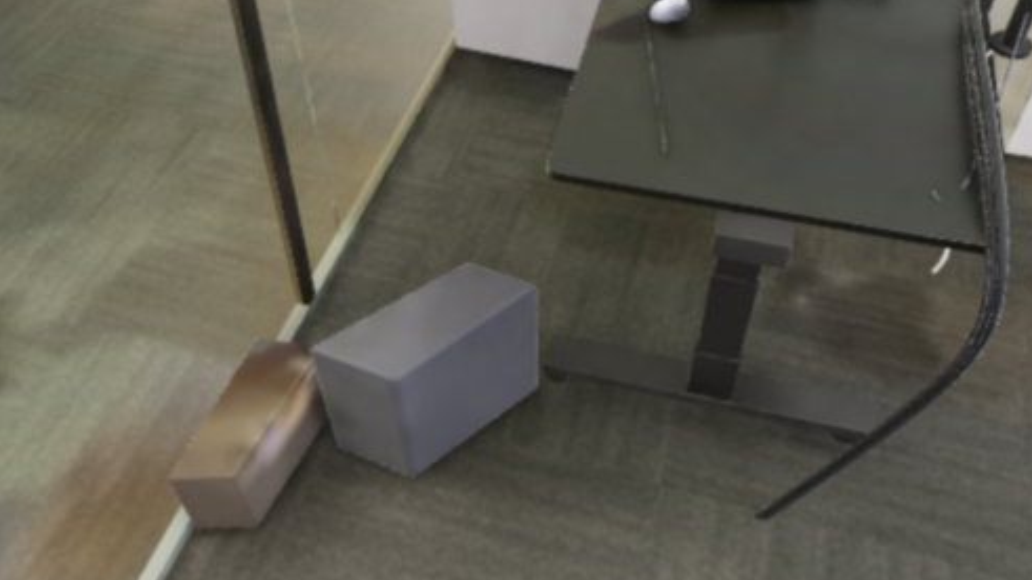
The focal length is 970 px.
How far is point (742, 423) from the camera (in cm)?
181.4
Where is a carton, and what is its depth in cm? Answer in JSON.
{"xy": [259, 394], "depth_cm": 167.9}
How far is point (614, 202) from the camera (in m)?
2.22
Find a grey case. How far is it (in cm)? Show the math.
Location: (480, 356)
Opposite edges: (332, 428), (537, 316)
Size in the image = sqrt((537 - 332)^2 + (428 - 316)^2) = 234 px
True size: about 41.9 cm
Distance from the camera = focal length * true size / size in the image = 970 * 41.9 / 234 = 173.7 cm
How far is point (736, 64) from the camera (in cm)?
147.9
